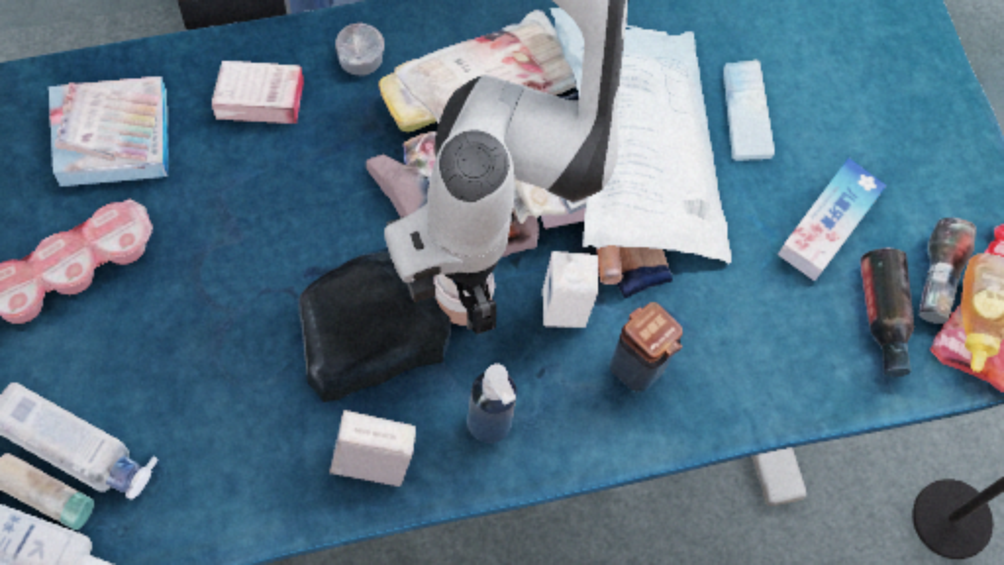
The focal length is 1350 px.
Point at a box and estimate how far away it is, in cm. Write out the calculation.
Pixel: (373, 454)
Opposite edges: (335, 441), (411, 458)
Apparent span = √((411 - 335)² + (458 - 441)²) = 78 px
Real span ≈ 8.6 cm
Distance = focal length × real span / apparent span = 1350 × 8.6 / 78 = 148.8 cm
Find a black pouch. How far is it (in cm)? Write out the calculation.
Pixel: (373, 330)
Opposite edges: (347, 262), (390, 380)
Apparent span = √((390 - 347)² + (380 - 262)²) = 126 px
Real span ≈ 15.0 cm
Distance = focal length × real span / apparent span = 1350 × 15.0 / 126 = 160.7 cm
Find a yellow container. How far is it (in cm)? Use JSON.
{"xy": [406, 108], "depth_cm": 170.3}
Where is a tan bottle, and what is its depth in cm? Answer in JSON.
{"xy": [30, 491], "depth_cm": 150.2}
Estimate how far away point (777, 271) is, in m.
1.698
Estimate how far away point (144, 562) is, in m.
1.517
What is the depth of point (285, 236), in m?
1.677
